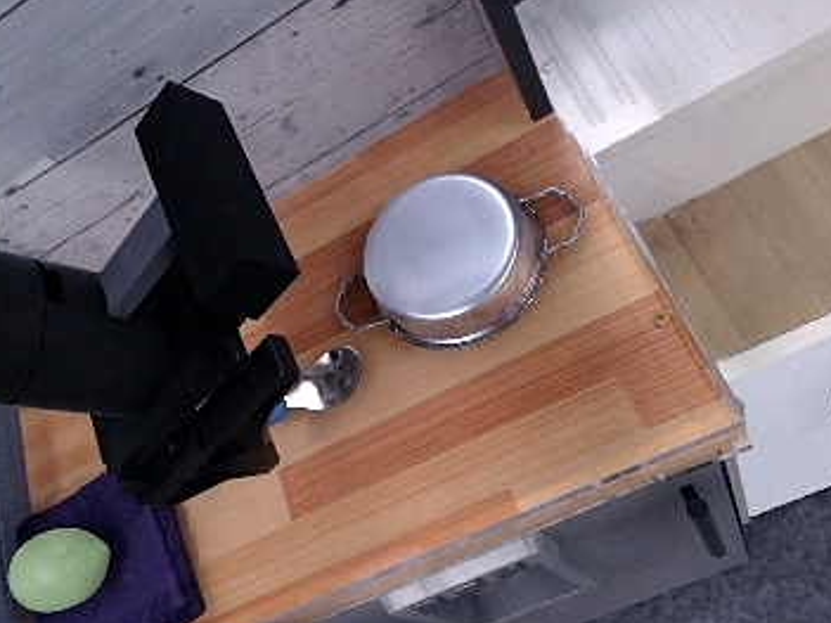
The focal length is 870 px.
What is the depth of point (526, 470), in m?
0.426
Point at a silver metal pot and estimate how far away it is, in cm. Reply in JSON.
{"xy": [422, 242], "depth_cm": 46.1}
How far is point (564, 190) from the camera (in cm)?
46.9
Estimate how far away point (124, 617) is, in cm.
48.6
